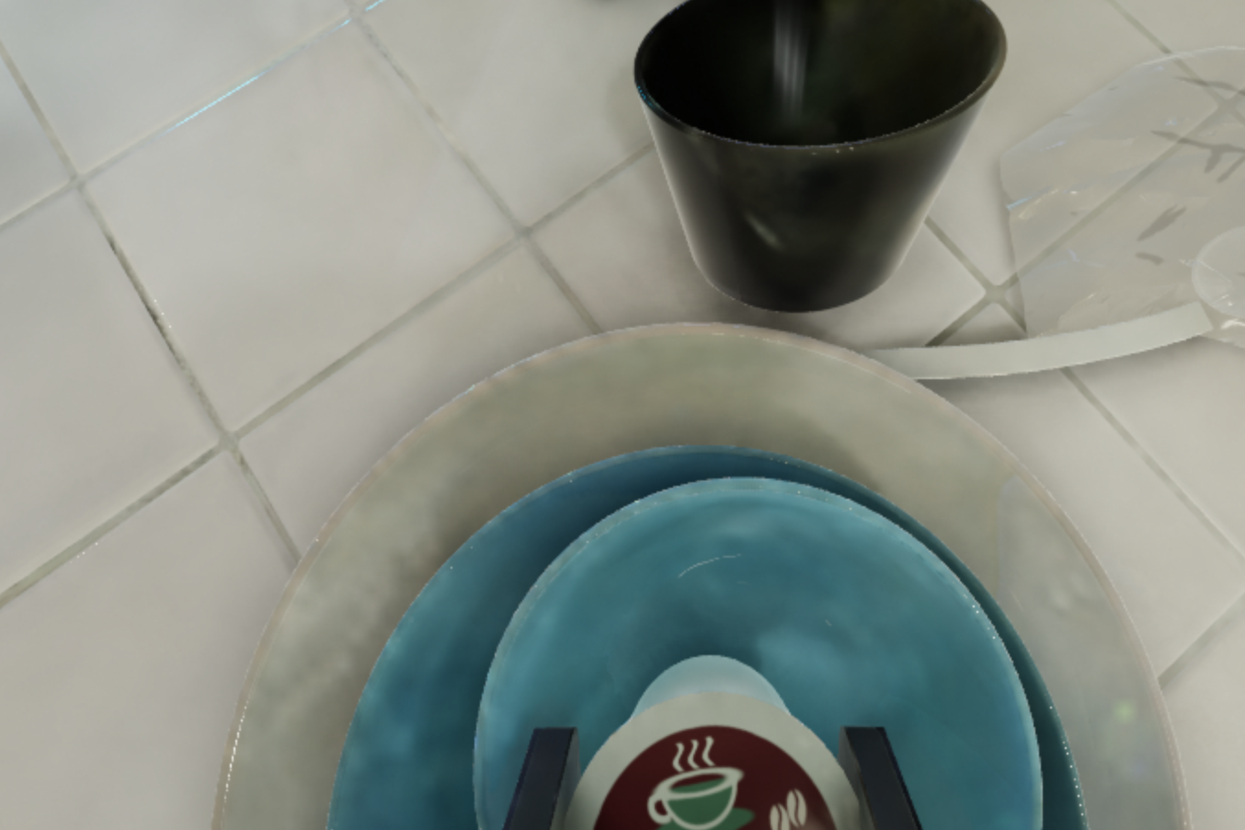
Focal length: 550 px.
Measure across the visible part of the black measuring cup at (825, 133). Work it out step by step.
True size ≈ 7.7 cm
Edge pixels: (636, 54), (943, 183)
Size in the image = √((943 - 636)² + (183 - 54)²) = 333 px
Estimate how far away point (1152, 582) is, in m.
0.163
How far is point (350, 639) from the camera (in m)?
0.144
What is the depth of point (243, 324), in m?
0.181
